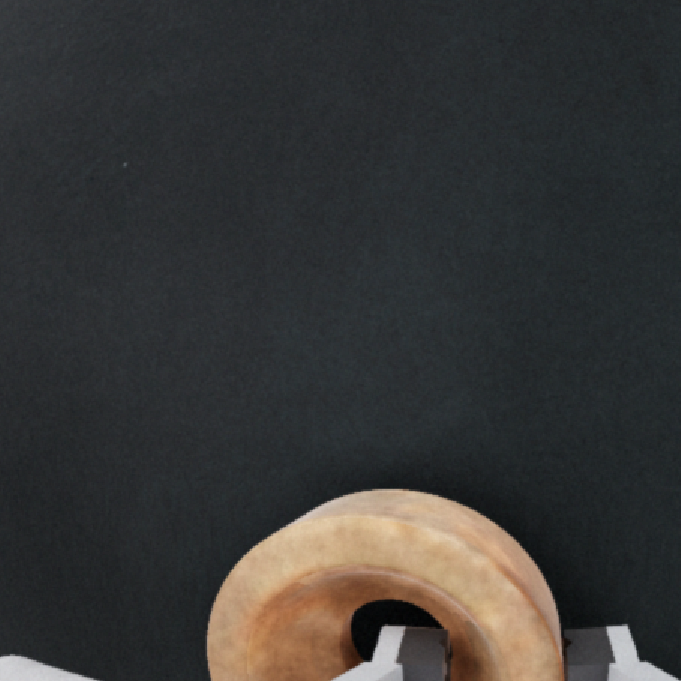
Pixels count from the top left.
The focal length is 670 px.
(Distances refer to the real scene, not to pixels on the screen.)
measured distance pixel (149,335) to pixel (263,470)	2 inches
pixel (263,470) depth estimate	7 inches
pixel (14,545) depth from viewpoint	8 inches
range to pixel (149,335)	8 inches
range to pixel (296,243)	7 inches
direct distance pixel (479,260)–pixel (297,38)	4 inches
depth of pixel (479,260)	7 inches
